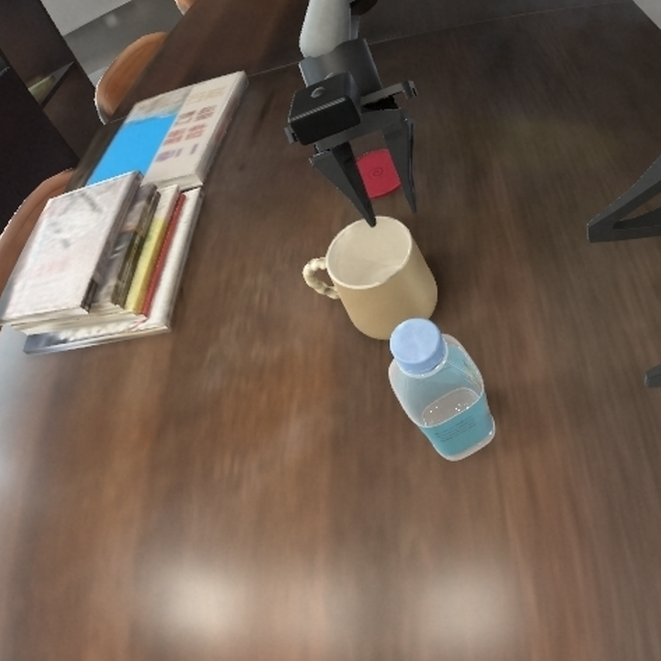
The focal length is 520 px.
(1) Of the yellow book at 143,273 and the point at 596,234, which lies nearer to the camera?
Solution: The point at 596,234 is closest.
(2) How much more distant than the cream mug at 389,266 is the point at 220,78?
Solution: 13.9 in farther.
(3) Tell me how far it is between the point at 220,78 and the cream mug at 389,266.
Solution: Close to 23.8 in.
